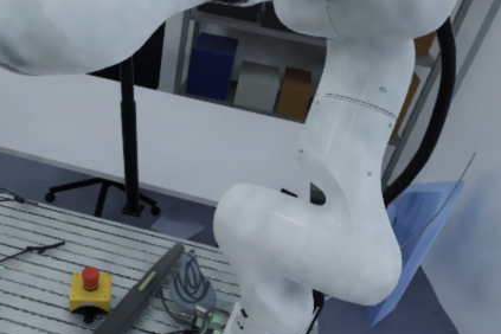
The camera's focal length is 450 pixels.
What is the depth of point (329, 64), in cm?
59.3
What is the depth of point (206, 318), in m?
0.858
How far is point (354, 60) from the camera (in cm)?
56.0
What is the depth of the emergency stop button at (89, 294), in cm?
85.3
